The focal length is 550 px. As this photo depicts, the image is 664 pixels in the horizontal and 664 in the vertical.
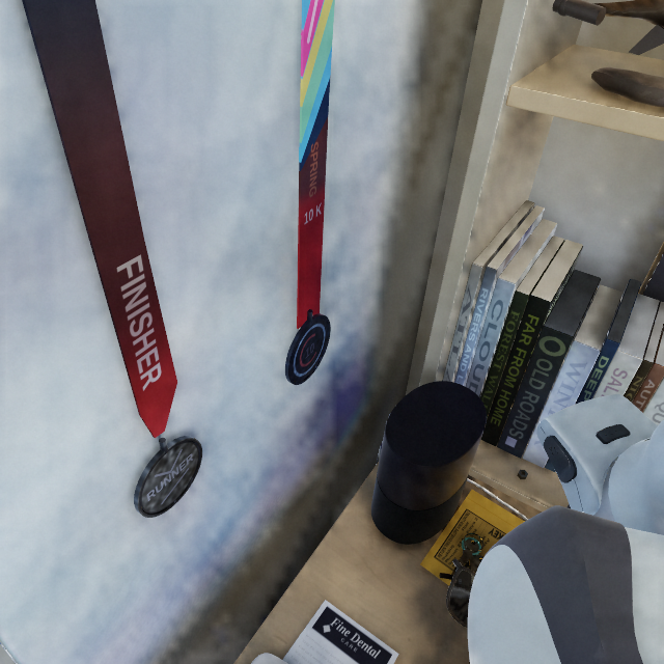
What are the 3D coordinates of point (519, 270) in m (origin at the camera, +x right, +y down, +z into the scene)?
(0.217, -0.072, 0.643)

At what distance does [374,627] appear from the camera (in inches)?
23.43

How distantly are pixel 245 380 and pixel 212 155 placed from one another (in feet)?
0.76

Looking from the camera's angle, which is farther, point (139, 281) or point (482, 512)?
point (482, 512)

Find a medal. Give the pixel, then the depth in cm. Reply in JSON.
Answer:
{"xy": [312, 213], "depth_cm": 52.0}

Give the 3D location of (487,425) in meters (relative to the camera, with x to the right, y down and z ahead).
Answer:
(0.214, 0.130, 0.765)

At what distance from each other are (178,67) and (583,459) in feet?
1.11

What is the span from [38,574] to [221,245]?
0.27 m

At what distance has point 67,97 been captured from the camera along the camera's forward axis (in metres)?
0.27

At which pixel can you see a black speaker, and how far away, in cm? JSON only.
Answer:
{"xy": [406, 481], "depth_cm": 59.1}

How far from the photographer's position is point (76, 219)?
30.9 centimetres

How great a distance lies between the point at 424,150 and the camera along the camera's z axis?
27.98 inches

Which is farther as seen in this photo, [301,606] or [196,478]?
[301,606]

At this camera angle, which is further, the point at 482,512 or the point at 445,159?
the point at 445,159

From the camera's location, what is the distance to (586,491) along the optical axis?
331mm

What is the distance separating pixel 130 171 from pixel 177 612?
1.631 ft

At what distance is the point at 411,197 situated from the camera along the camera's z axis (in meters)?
0.73

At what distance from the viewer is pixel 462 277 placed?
2.001 feet

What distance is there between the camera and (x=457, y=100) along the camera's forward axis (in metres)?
0.74
